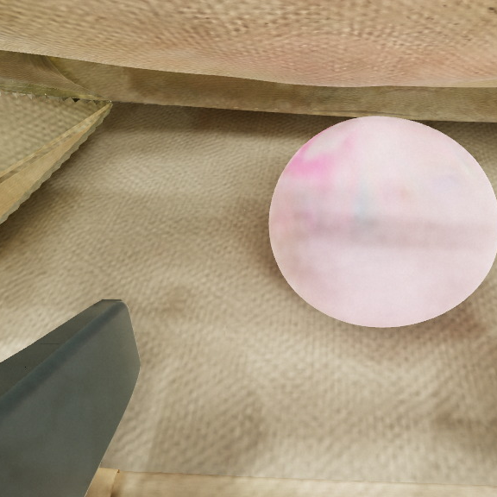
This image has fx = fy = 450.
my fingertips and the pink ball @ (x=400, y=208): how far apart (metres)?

0.034

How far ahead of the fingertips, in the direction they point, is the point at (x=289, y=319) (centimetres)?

2.5

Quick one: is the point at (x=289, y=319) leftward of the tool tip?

Yes.

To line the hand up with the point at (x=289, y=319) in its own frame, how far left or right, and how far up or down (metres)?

left by 0.013, then down by 0.014

